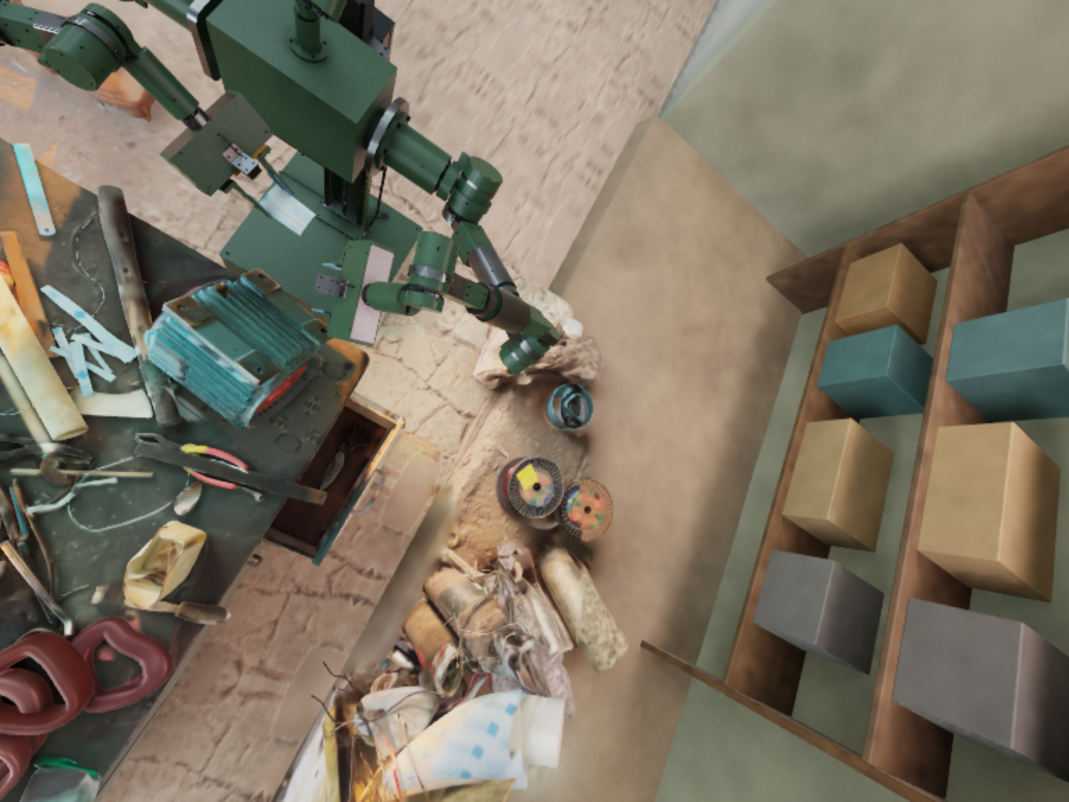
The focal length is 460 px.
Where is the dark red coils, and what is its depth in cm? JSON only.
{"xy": [64, 677], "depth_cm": 70.4}
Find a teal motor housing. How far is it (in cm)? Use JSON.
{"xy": [249, 334], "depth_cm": 75.7}
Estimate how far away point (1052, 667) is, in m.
1.199
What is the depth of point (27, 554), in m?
0.747
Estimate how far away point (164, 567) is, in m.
0.821
